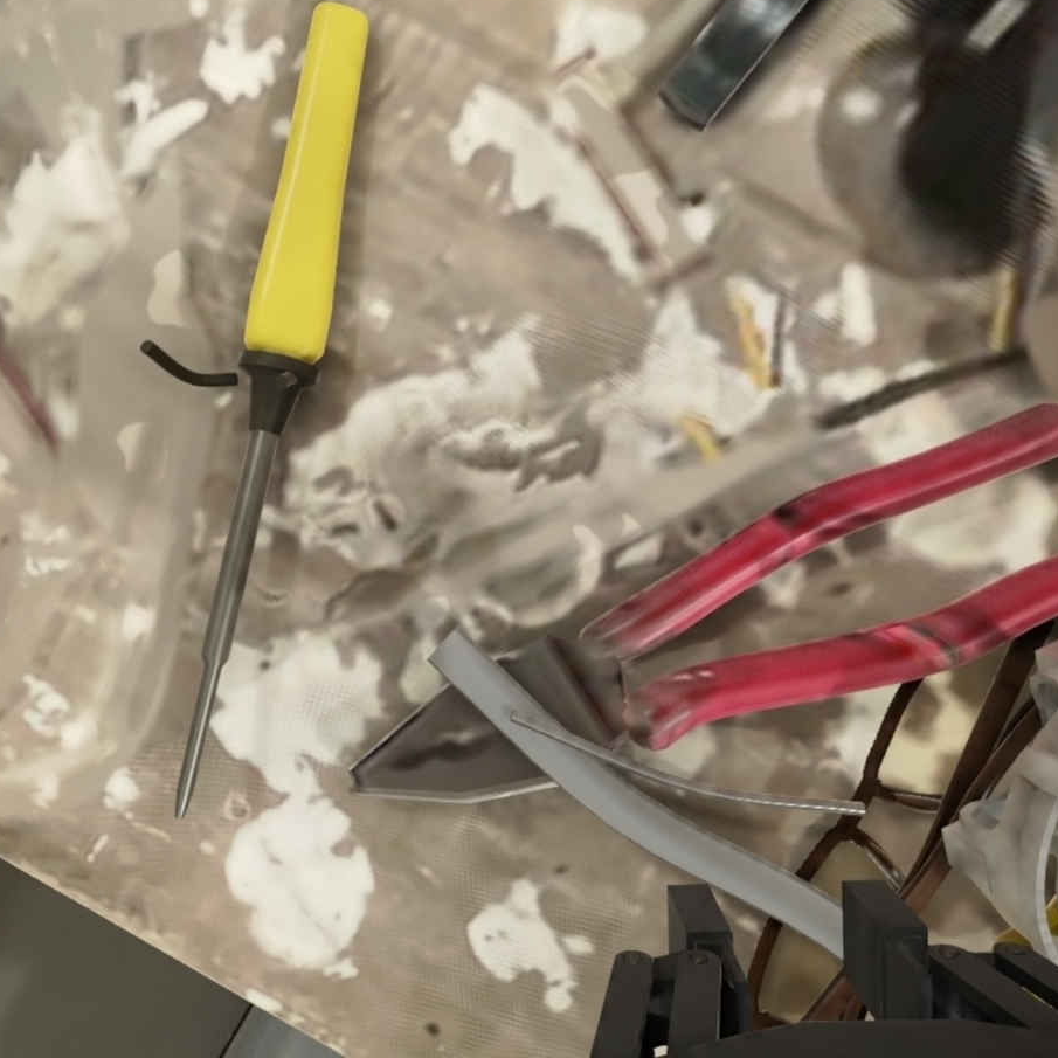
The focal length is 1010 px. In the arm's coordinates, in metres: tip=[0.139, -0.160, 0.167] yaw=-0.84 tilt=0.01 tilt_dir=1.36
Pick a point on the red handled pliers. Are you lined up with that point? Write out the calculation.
Red handled pliers: pixel (561, 686)
Spot straight below the gripper: (684, 775)
Gap right in the image: about -0.035 m
Gap up in the image: about 0.030 m
Image right, in the arm's axes = (cos(yaw), sin(yaw)) = (cos(-0.84), sin(-0.84)) = (0.667, -0.745)
Image up, in the arm's axes = (-sin(yaw), cos(yaw)) = (0.745, 0.667)
Move = gap right * image right + gap up * image up = -0.035 * (0.667, -0.745) + 0.030 * (0.745, 0.667) = (-0.001, 0.046) m
Target = tip + move = (0.139, -0.160) + (-0.001, 0.046) = (0.138, -0.114) m
Distance to move = sqrt((-0.001)^2 + 0.046^2) = 0.046 m
Lined up (within 0.02 m)? 0.046 >= 0.02, so no
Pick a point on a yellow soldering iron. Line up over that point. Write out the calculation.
Yellow soldering iron: pixel (289, 352)
Spot straight below the gripper: (684, 775)
Gap right in the image: about -0.104 m
Gap up in the image: about 0.121 m
Image right, in the arm's axes = (cos(yaw), sin(yaw)) = (cos(-0.84), sin(-0.84)) = (0.667, -0.745)
Image up, in the arm's axes = (-sin(yaw), cos(yaw)) = (0.745, 0.667)
Move = gap right * image right + gap up * image up = -0.104 * (0.667, -0.745) + 0.121 * (0.745, 0.667) = (0.021, 0.158) m
Target = tip + move = (0.139, -0.160) + (0.021, 0.158) = (0.160, -0.002) m
Distance to move = sqrt(0.021^2 + 0.158^2) = 0.159 m
Lined up before the move (within 0.02 m)? 0.159 >= 0.02, so no
